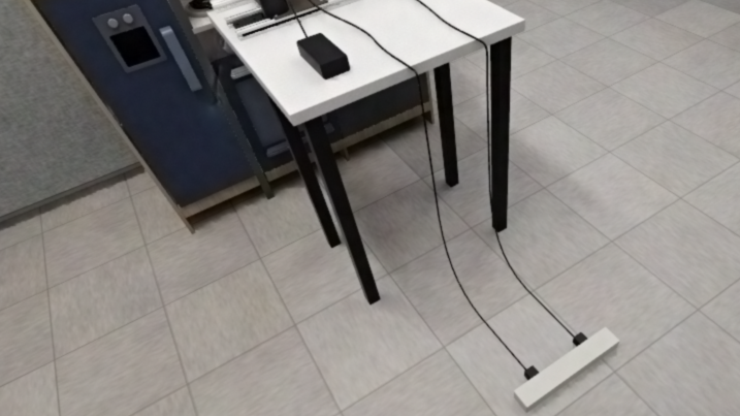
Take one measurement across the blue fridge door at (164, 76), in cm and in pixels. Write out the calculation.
Physical span ≈ 25.6 cm
Endpoints: (108, 105), (198, 60)
Apparent span = √((198 - 108)² + (105 - 60)²) = 101 px
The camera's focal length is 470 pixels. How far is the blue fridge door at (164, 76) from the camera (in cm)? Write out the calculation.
Depth = focal length · physical span / apparent span = 470 · 25.6 / 101 = 119.1 cm
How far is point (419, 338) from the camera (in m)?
1.280
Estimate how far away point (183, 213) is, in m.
1.557
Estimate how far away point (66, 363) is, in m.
1.324
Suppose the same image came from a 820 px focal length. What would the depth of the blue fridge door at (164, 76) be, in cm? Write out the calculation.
Depth = focal length · physical span / apparent span = 820 · 25.6 / 101 = 207.8 cm
